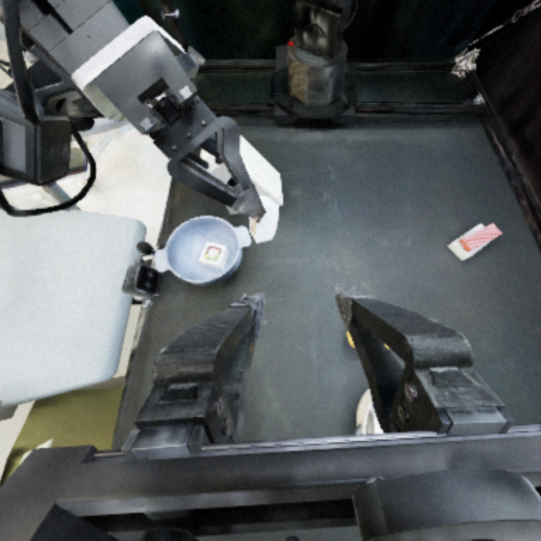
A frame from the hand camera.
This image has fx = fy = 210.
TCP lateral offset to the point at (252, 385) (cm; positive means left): 6.5
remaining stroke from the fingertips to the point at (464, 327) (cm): 13.0
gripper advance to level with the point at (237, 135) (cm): 5.1
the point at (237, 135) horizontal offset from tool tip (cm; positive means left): 4.0
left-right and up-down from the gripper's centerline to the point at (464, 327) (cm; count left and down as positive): -29.2, 17.8
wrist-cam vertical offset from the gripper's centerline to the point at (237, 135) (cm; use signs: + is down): -9.4
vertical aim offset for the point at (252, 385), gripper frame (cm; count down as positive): 23.1
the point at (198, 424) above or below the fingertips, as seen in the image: below
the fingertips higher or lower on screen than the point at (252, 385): higher
